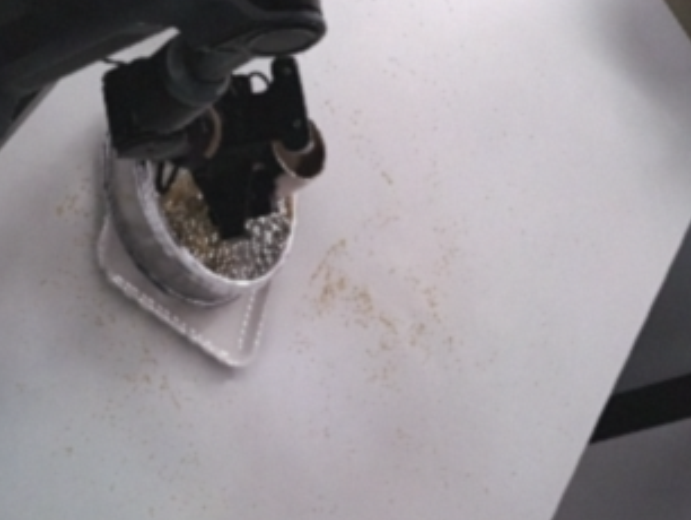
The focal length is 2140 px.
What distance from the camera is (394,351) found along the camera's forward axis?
208.6 cm

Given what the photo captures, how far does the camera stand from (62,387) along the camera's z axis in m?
1.764

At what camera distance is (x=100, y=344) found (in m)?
1.808

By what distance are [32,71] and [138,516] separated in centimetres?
45.5

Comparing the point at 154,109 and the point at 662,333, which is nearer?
the point at 154,109

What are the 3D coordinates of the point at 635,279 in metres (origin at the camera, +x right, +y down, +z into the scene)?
(0.330, 0.022, 2.432)

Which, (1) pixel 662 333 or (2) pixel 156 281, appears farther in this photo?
(1) pixel 662 333

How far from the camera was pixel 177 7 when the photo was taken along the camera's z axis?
4.652ft

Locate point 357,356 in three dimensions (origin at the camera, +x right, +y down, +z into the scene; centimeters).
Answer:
(1.2, 9.2, 204.6)

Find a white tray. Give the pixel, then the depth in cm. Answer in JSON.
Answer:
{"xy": [240, 328], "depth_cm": 193.3}

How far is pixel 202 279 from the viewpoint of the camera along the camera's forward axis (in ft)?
6.063

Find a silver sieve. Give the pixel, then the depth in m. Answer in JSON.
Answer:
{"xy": [184, 286], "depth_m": 1.859}

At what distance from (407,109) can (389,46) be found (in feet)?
0.225

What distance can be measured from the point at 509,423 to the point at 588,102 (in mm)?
455

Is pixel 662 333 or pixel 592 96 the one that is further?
pixel 662 333

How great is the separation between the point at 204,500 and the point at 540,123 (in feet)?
2.382

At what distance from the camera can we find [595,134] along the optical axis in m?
2.452

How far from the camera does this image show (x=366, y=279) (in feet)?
6.846

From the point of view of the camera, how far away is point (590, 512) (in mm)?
2993
